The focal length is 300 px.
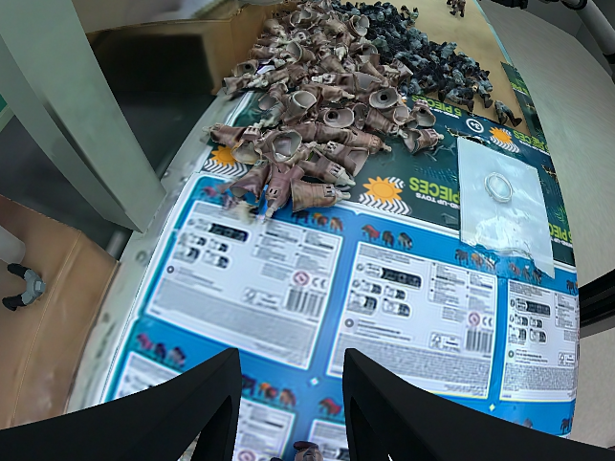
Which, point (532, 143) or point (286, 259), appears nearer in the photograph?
point (286, 259)

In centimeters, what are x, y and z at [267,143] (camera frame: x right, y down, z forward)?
(-3.5, -7.7, 25.6)

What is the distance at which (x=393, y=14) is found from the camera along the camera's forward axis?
0.399m

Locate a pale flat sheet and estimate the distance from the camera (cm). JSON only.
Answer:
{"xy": [516, 213], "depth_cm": 25.7}

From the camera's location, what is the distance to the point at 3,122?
0.354 meters

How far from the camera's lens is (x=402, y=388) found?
4.7 centimetres

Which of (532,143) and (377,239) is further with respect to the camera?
(532,143)

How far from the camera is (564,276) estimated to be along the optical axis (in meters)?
0.229

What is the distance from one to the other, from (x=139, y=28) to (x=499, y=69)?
1.883 feet

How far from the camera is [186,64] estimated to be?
31.9cm

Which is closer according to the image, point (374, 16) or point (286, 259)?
point (286, 259)

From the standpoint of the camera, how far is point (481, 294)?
22.1cm

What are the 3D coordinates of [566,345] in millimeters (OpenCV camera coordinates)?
(249, 109, 196)

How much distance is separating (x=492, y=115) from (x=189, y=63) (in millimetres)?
404

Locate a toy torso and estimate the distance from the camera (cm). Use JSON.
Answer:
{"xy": [247, 158], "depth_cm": 27.1}

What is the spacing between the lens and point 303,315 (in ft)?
0.692

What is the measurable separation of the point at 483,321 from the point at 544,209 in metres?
0.164

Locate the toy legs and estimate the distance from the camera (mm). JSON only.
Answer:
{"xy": [35, 281], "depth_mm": 142}

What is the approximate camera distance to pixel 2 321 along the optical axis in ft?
0.440

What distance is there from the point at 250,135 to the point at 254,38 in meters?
0.179
